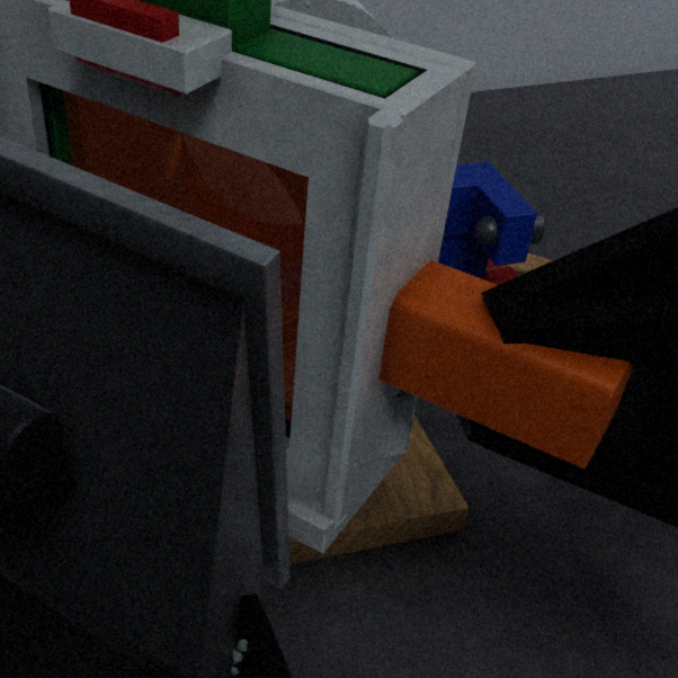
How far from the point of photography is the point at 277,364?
0.114 metres

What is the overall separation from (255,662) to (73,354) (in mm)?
37

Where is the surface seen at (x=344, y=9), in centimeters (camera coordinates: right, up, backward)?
(0.1, 7.1, -20.2)

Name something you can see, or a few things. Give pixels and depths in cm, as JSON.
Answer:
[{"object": "housing", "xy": [383, 273], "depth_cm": 13.1}]

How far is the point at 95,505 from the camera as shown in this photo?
0.240 ft

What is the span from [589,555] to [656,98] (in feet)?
1.553

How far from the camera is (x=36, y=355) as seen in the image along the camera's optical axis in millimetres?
90

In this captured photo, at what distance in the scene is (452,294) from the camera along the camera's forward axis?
141mm

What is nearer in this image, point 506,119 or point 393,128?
point 393,128

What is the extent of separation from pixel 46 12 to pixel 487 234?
0.389 ft

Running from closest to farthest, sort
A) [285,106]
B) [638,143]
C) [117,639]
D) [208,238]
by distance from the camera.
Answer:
[117,639] → [208,238] → [285,106] → [638,143]

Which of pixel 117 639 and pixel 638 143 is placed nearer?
pixel 117 639

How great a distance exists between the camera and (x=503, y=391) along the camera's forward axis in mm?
136

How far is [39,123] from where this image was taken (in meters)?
0.154

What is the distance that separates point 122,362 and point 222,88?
0.174 ft

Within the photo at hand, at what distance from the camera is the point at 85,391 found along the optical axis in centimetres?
8.6

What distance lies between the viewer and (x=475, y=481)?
34.1 centimetres

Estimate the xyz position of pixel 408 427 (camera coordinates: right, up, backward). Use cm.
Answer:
(1.3, -1.7, -16.7)
